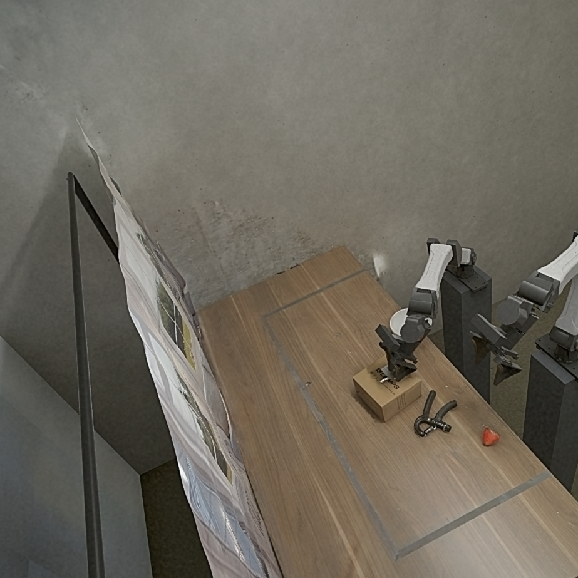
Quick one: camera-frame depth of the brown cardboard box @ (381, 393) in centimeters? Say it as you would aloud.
one hundred fifty centimetres
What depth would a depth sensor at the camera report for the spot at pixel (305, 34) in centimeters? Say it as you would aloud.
one hundred sixty-nine centimetres
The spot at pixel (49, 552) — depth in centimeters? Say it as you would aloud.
one hundred sixty centimetres
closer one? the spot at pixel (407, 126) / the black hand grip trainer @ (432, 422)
the black hand grip trainer @ (432, 422)
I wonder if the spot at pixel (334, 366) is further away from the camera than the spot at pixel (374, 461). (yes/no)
yes
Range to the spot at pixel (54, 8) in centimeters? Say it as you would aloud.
one hundred forty-two centimetres
